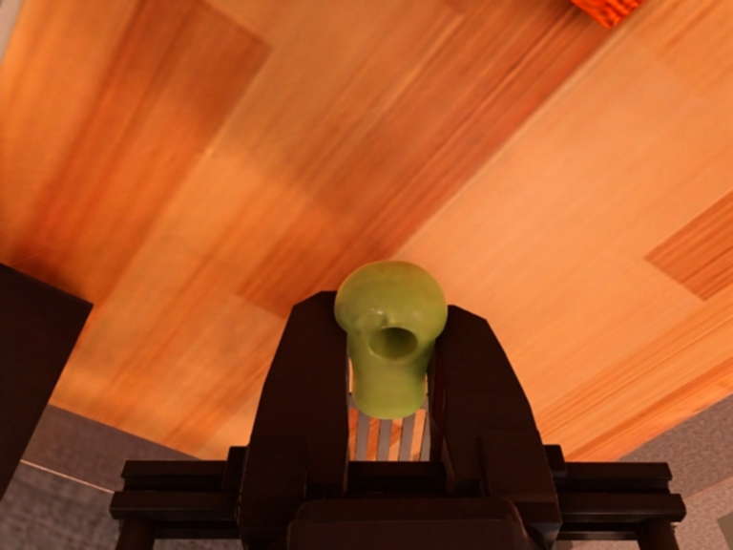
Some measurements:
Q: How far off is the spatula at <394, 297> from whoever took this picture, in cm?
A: 12.3
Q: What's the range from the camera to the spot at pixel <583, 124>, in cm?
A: 15.5
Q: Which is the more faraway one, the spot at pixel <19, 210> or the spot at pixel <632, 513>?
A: spot at pixel <19, 210>
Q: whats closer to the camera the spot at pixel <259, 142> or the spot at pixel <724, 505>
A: spot at pixel <259, 142>
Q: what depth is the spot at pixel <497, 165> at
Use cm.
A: 16.2
